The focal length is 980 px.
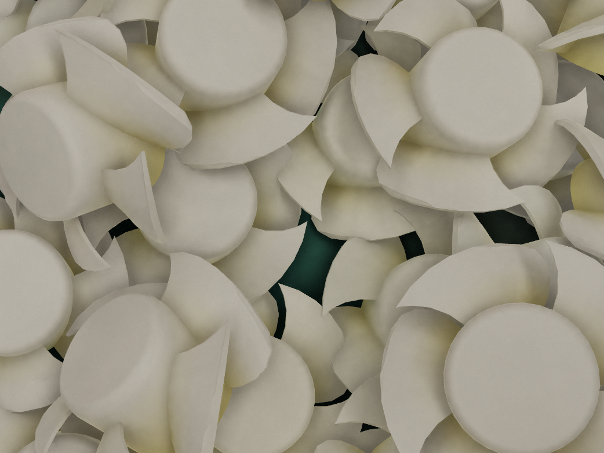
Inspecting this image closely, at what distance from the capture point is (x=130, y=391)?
0.164m

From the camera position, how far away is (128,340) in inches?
6.67

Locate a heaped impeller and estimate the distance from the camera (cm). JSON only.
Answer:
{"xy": [472, 418], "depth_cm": 15.7}

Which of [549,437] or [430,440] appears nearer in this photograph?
[549,437]

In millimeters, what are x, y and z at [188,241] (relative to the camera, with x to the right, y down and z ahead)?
(-22, 3, 194)

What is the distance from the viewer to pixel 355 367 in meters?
0.203

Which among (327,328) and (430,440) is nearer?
(430,440)

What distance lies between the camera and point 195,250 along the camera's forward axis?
19.4cm

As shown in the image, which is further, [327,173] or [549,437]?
[327,173]

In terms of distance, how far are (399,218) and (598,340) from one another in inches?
2.20

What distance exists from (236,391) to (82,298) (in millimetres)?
36

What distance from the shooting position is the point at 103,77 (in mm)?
168

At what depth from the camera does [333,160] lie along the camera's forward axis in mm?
204

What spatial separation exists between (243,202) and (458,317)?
2.11 inches

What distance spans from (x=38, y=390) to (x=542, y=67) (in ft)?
0.392

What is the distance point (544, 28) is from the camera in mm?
199

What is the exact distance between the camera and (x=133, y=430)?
17.0 centimetres

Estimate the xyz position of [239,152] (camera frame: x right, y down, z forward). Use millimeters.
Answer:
(-12, -14, 189)
